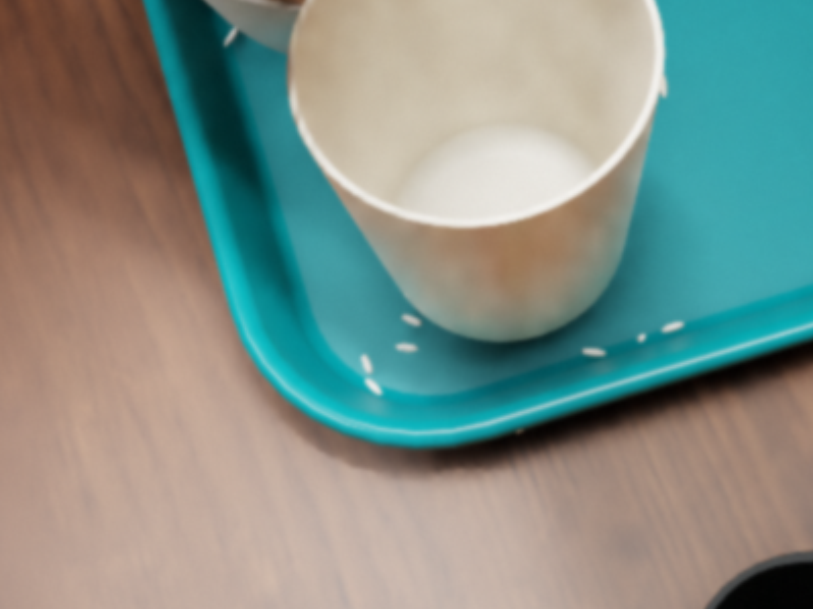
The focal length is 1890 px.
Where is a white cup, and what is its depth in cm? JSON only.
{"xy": [526, 129], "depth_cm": 45.9}
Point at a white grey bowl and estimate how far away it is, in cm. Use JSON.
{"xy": [278, 29], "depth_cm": 44.8}
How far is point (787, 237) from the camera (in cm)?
44.9
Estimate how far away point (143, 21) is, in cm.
49.7
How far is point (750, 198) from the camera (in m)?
0.45
